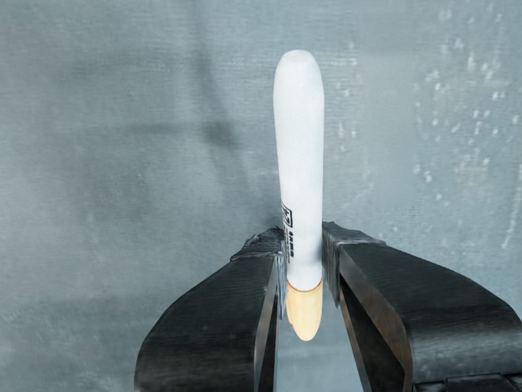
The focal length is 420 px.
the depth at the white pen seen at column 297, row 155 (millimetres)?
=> 96
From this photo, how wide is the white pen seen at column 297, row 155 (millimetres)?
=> 11
